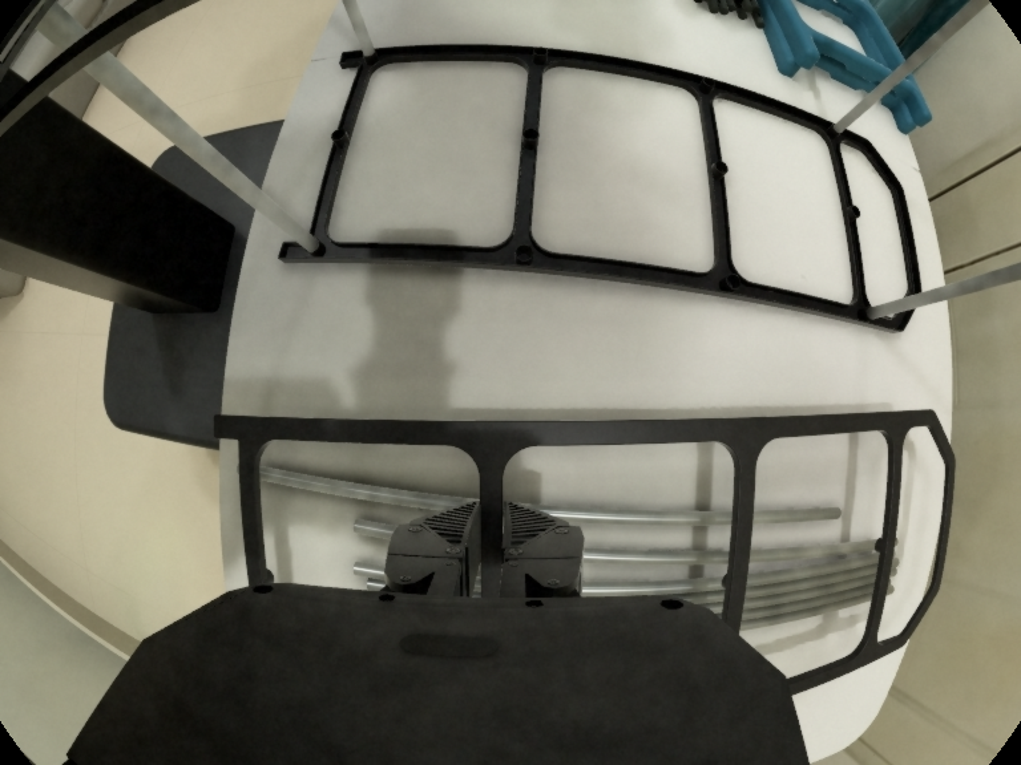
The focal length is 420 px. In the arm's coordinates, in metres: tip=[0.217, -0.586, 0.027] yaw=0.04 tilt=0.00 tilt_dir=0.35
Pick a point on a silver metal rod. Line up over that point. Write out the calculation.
Silver metal rod: at (799, 606)
Spot straight below the gripper: (495, 511)
Gap right in the image: about 0.215 m
Gap up in the image: about -0.088 m
Image right, in the arm's axes = (cos(yaw), sin(yaw)) = (cos(0.04), sin(0.04)) = (0.999, 0.040)
Image up, in the arm's axes = (-sin(yaw), cos(yaw)) = (-0.040, 0.999)
Move = gap right * image right + gap up * image up = 0.215 * (0.999, 0.040) + (-0.088) * (-0.040, 0.999) = (0.218, -0.079) m
Goal = tip + move = (0.217, -0.586) + (0.218, -0.079) = (0.435, -0.665) m
Length of the move = sqrt(0.218^2 + (-0.079)^2) = 0.232 m
Already lined up (within 0.02 m)? 0.232 >= 0.02, so no
